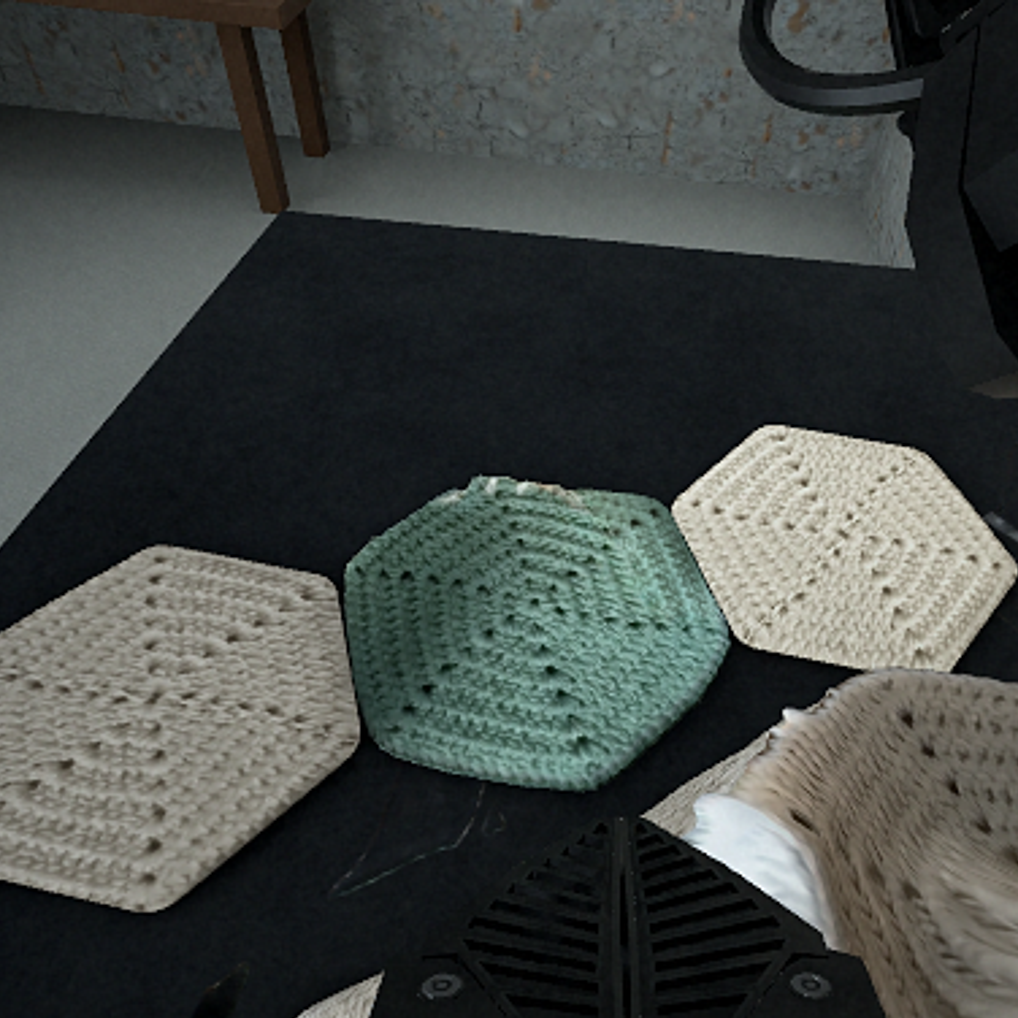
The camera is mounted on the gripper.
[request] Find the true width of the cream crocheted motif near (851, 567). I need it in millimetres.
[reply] about 165 mm
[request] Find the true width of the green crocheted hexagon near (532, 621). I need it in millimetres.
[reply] about 169 mm
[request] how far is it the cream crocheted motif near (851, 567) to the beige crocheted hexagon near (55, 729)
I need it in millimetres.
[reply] about 348 mm
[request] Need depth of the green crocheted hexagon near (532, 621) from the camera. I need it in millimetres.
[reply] about 392 mm
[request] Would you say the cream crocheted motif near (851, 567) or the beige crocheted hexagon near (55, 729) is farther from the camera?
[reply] the cream crocheted motif
